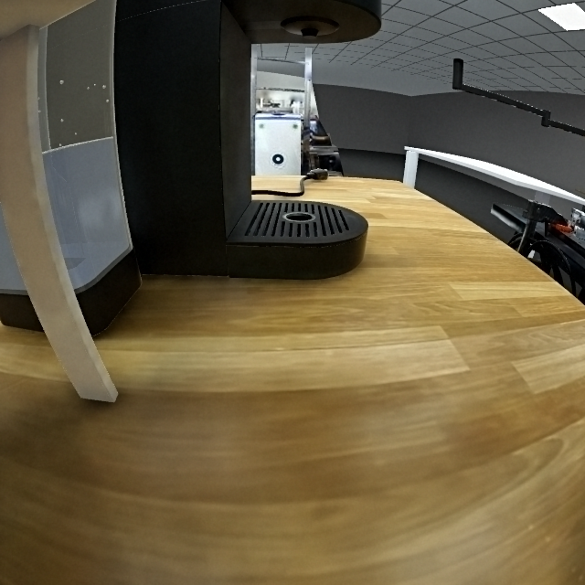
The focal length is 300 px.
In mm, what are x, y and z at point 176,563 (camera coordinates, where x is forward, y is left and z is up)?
(63, 37, -86)

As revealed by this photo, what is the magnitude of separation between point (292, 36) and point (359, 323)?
0.246m

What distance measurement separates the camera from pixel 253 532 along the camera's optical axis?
0.076 m

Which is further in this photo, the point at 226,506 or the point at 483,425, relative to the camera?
the point at 483,425

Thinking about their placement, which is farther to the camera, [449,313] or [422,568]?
[449,313]

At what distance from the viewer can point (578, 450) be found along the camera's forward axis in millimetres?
84

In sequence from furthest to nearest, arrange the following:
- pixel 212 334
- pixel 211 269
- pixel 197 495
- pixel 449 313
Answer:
pixel 211 269, pixel 449 313, pixel 212 334, pixel 197 495

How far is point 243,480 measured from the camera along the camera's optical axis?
93mm

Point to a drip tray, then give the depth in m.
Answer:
[319,250], 0.205 m

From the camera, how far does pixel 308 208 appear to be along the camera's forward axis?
276 mm

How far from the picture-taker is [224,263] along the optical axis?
0.692ft

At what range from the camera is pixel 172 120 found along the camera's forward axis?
0.517 feet

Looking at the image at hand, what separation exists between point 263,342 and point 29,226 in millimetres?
125

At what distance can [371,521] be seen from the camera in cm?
7.9

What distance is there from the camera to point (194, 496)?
0.280 ft

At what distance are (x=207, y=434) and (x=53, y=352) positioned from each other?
0.117 meters

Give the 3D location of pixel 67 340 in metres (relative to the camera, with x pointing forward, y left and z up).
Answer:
(0.096, 0.091, -0.019)

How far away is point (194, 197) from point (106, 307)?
9.1cm
